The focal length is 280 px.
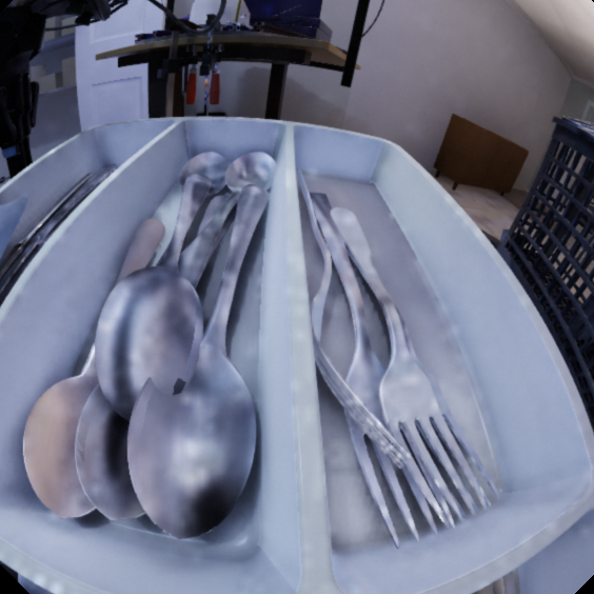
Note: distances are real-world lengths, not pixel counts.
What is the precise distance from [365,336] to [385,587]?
3.54 inches

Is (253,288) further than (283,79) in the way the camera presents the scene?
No

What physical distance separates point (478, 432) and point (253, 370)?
9.7 cm

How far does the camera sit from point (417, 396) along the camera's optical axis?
96mm

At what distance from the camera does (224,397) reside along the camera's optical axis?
8.9cm

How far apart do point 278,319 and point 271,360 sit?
1.3cm

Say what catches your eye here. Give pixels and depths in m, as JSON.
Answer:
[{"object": "fork", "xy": [403, 387], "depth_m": 0.098}, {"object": "spoon", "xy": [164, 352], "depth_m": 0.083}]

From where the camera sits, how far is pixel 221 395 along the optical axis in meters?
0.090

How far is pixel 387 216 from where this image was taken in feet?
0.657

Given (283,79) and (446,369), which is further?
(283,79)

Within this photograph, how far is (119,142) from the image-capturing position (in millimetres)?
196

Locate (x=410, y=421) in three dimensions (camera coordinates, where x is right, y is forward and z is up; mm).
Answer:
(40, 88, -45)

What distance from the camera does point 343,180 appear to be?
0.236m

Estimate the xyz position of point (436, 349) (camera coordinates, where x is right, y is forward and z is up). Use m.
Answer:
(0.065, 0.119, -0.025)

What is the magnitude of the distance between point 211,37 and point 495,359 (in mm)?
672

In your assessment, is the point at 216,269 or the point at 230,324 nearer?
the point at 230,324

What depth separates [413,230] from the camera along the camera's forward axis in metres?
0.173

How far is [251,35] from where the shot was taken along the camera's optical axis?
0.401 m
